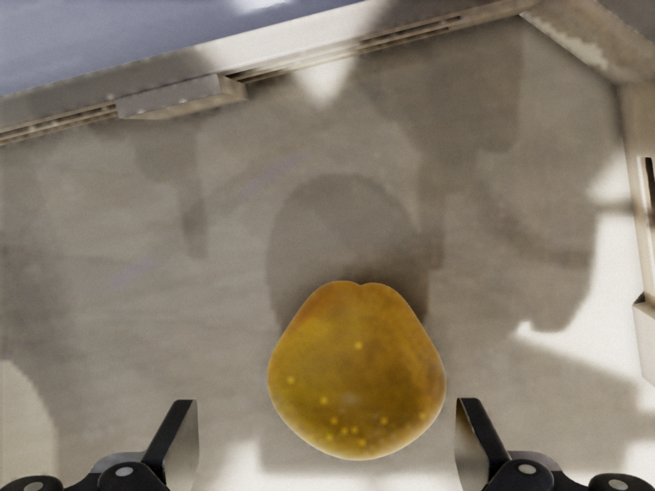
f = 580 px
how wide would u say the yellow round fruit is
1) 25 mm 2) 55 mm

2

